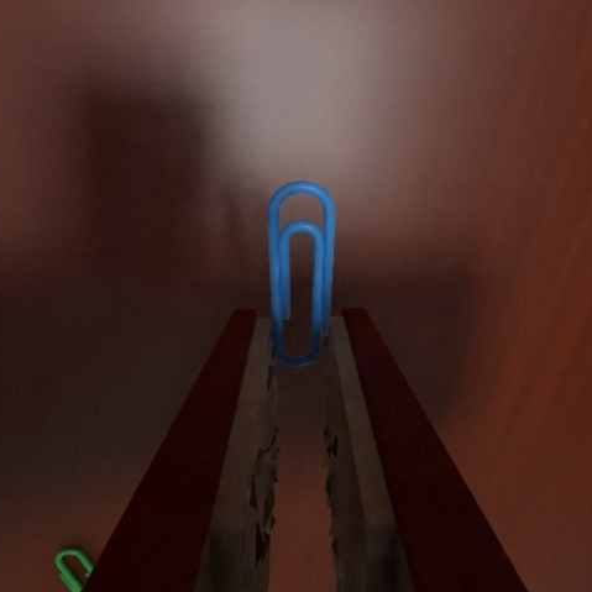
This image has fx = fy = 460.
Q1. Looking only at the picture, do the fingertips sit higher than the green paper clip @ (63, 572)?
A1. Yes.

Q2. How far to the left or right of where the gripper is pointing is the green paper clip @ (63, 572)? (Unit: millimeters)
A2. From here, 58 millimeters to the left.

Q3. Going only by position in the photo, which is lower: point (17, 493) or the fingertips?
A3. In the photo, point (17, 493) appears lower than the fingertips.

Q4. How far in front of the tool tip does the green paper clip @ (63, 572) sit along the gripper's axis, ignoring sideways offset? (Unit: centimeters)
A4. About 2.5 centimeters.

